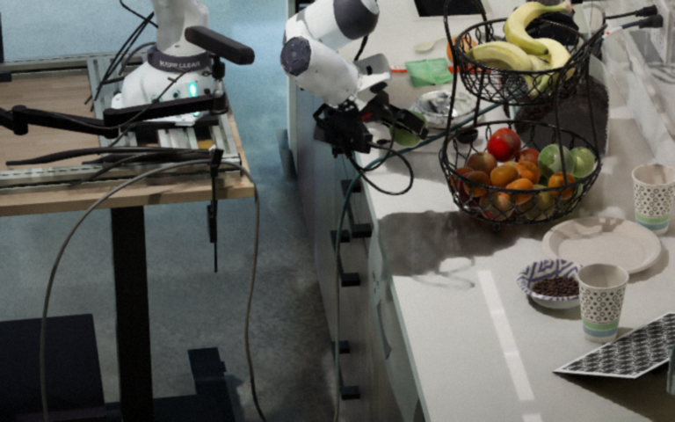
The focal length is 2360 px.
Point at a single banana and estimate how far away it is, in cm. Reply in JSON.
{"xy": [524, 40], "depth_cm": 442.1}
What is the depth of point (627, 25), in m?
4.652
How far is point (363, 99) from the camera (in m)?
4.254
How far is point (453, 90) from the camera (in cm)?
444.6
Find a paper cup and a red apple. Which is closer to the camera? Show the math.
Paper cup: pixel (606, 294), depth ~ 406.9 cm
Red apple: pixel (507, 149), depth ~ 461.4 cm
Depths: 406.9 < 461.4
Answer: paper cup
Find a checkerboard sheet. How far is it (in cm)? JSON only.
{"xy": [634, 352], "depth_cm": 403.2}
